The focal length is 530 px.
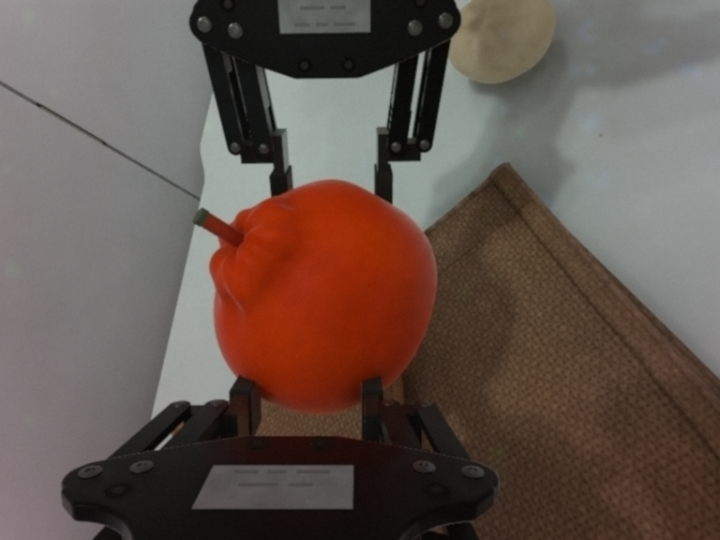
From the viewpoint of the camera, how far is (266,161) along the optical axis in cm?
20.2

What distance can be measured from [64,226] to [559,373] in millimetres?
406

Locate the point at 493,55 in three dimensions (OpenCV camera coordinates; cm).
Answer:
(8.0, -12.8, 31.6)

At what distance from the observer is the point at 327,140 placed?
1.459 ft

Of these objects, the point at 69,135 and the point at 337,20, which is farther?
the point at 69,135

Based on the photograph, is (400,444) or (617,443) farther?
(617,443)

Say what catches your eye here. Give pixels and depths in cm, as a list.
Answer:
- orange (321, 289): 16.0 cm

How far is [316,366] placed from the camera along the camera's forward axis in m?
0.163

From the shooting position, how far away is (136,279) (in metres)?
0.490

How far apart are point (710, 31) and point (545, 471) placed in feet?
0.799

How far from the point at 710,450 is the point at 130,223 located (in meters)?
0.470

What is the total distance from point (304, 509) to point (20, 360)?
1.272 feet

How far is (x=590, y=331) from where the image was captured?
0.229m

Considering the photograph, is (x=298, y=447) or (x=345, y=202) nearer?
(x=298, y=447)

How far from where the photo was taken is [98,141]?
0.488m

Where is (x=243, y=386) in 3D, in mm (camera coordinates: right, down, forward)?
(-37, 37, 166)

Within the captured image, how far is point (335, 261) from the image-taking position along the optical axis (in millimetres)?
161

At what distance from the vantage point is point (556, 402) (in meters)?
0.225
